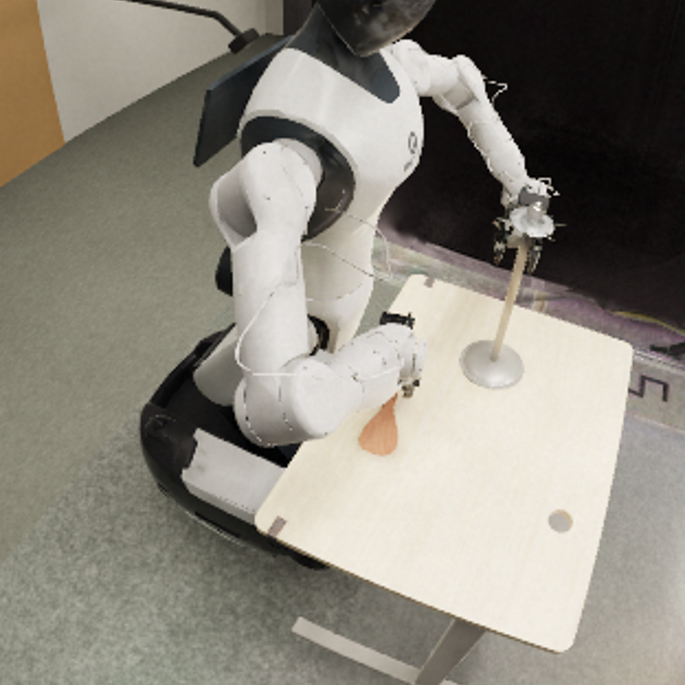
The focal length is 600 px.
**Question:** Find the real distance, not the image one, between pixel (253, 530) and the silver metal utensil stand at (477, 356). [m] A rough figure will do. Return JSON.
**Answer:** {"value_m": 0.7}

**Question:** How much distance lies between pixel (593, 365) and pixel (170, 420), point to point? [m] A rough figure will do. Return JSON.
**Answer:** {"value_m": 1.1}

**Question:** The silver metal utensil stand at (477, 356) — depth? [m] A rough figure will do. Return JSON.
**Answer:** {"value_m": 1.3}

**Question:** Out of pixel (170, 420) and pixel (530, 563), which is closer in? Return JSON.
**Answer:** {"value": "pixel (530, 563)"}

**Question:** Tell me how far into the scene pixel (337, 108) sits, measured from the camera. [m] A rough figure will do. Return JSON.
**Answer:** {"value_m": 0.8}

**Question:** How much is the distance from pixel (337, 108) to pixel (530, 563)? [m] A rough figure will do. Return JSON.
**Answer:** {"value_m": 0.8}

